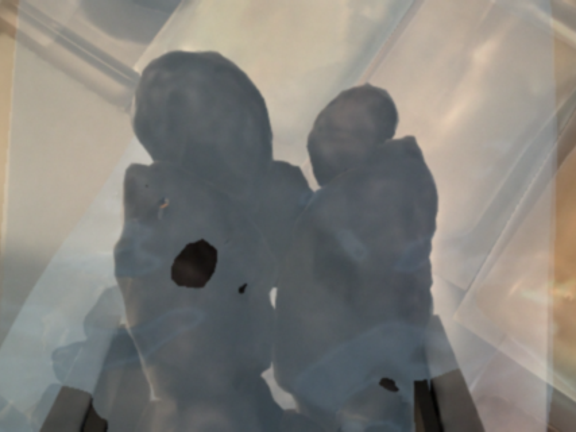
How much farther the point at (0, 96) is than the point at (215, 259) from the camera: 20.0cm.
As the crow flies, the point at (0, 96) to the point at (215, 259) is 24.3cm.
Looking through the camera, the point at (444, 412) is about 8.6cm away.
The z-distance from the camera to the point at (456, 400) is 8.8cm.
